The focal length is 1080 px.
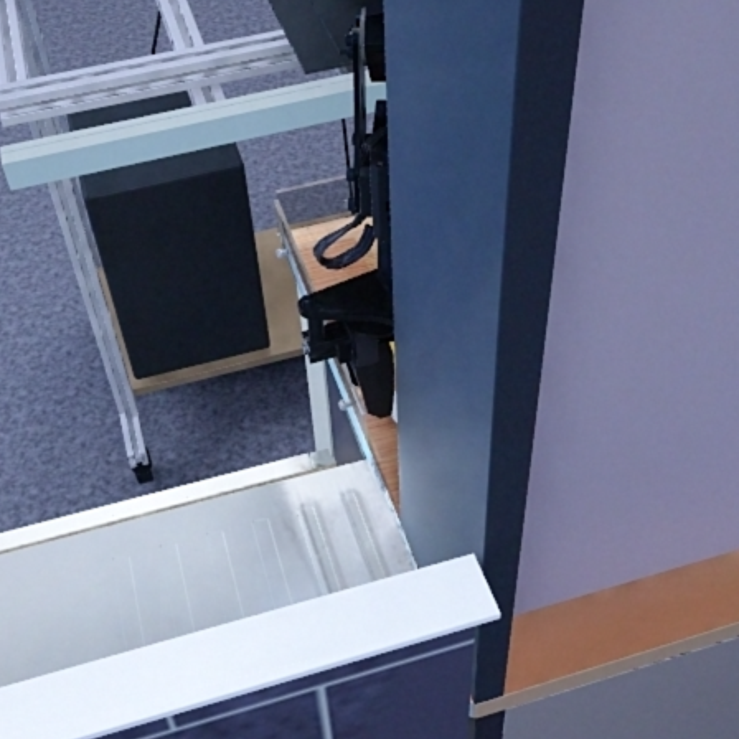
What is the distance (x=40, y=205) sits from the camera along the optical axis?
159.7cm

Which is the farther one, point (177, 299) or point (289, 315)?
point (289, 315)

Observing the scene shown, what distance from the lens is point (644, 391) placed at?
1.137 feet

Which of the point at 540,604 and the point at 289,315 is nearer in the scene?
the point at 540,604

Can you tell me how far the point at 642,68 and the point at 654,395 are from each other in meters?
0.126

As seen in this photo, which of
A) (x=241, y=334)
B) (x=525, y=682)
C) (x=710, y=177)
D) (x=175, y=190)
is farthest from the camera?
(x=241, y=334)

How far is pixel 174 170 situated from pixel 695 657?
0.767 meters

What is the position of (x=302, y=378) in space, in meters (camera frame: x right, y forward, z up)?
(-0.083, 1.337, -0.011)

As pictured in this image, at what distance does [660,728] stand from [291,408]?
0.865 meters

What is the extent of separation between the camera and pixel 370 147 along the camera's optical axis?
368mm

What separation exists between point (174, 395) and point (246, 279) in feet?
0.763

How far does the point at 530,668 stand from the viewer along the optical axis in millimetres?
411

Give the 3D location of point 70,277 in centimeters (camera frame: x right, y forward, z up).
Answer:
(-41.3, 148.3, 12.6)

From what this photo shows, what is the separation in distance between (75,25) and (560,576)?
180.7 cm

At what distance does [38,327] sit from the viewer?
141.7 cm

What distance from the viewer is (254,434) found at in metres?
1.278

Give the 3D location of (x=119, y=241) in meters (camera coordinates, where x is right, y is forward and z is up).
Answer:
(-0.251, 1.080, 0.128)

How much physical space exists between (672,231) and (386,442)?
0.217 m

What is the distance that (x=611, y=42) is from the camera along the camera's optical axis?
24.7 cm

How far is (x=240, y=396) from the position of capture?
1320 millimetres

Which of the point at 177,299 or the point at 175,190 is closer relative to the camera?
the point at 175,190

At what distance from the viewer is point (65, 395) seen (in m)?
1.333

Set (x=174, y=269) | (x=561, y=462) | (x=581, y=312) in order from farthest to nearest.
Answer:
(x=174, y=269)
(x=561, y=462)
(x=581, y=312)
